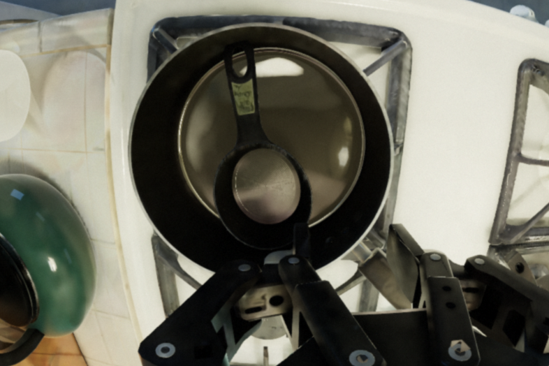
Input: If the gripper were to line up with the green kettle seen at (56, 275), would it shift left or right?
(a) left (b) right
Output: (a) left
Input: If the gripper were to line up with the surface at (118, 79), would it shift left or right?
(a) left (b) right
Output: (a) left
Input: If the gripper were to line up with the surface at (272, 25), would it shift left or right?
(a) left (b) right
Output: (a) left
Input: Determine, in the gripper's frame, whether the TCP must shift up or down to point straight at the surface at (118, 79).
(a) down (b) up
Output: (b) up
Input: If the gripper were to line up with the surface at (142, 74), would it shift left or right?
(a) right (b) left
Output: (b) left
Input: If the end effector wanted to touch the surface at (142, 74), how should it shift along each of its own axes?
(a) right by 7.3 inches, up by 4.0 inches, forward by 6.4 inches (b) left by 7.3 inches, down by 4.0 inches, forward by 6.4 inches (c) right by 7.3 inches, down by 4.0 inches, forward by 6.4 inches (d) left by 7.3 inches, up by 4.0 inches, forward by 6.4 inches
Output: (d) left by 7.3 inches, up by 4.0 inches, forward by 6.4 inches
